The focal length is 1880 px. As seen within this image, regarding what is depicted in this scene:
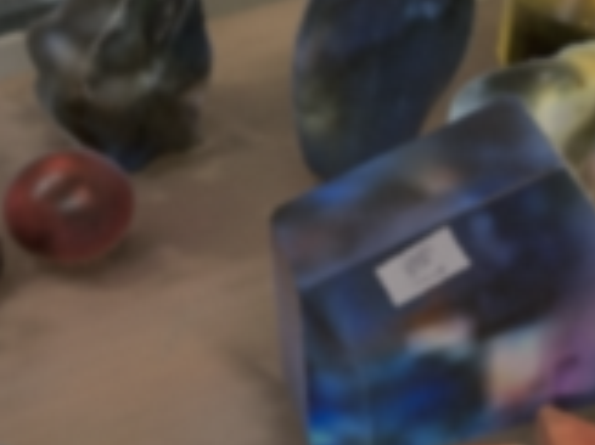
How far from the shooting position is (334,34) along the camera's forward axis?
812 mm

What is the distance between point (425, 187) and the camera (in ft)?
2.18

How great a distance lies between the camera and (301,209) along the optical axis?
0.67 m

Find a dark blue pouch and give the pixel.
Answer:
[392,38]

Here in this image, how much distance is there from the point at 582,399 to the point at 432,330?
7.7 cm

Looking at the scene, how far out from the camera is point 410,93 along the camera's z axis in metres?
0.84

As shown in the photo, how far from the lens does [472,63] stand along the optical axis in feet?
3.19

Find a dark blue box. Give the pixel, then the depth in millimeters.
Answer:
(432,297), 645 millimeters

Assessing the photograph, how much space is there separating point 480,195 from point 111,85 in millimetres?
256

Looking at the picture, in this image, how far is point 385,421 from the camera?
0.65m

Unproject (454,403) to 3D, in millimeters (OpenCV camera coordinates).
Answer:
(55, 64, 662)

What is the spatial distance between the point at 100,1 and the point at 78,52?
2.8cm

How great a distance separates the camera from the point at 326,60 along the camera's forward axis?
816mm

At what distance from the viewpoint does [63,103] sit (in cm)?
85.2

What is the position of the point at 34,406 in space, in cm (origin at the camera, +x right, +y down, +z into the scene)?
(-9.7, 6.8, 69.6)
